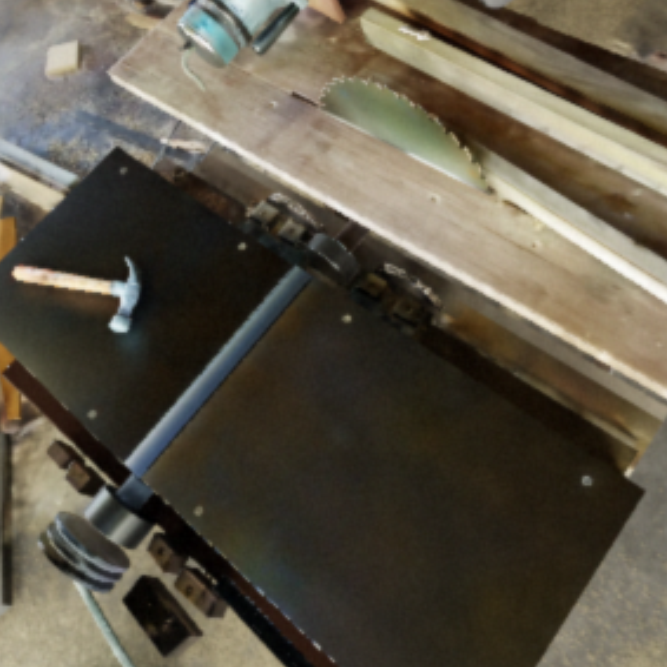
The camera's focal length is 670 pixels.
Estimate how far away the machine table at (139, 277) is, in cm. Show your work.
Real size ≈ 40.2 cm
Endpoints: (40, 383), (207, 207)
Size in the image = √((207 − 40)² + (383 − 207)²) = 243 px
Distance = focal length × real size / size in the image = 670 × 40.2 / 243 = 110.8 cm
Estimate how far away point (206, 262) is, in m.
1.134
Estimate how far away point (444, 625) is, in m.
0.827
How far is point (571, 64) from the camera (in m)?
1.120
